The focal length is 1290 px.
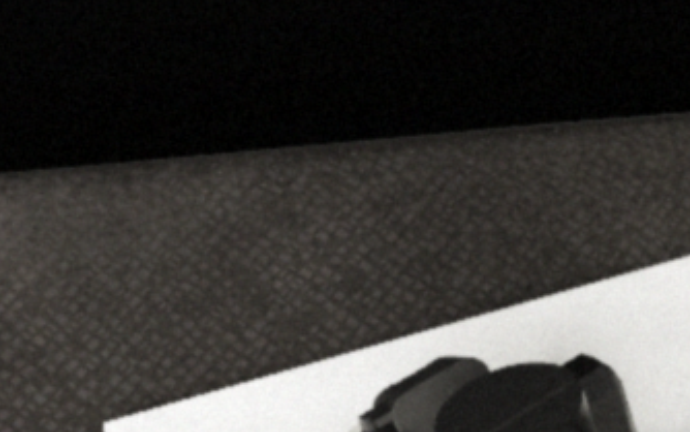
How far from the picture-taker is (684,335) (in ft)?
2.403

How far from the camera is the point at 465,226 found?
78.4 centimetres

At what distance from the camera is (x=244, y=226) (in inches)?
31.06

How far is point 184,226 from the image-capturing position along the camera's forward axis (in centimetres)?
79.0

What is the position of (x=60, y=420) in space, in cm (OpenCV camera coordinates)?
(-15.5, 11.3, 72.3)

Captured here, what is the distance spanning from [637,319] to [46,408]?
33.8cm

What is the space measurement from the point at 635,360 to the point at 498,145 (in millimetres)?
171

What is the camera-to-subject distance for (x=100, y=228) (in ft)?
2.595

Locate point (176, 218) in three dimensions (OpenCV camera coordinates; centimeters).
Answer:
(-10.1, 0.2, 79.4)

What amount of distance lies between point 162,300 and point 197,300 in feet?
0.066

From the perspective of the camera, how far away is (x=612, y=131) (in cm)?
82.0

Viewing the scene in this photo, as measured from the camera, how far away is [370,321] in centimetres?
75.1

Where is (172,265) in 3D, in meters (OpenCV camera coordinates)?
(-0.101, 0.030, 0.775)

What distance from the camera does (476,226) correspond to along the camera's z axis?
0.784 m

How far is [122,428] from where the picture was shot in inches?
28.04
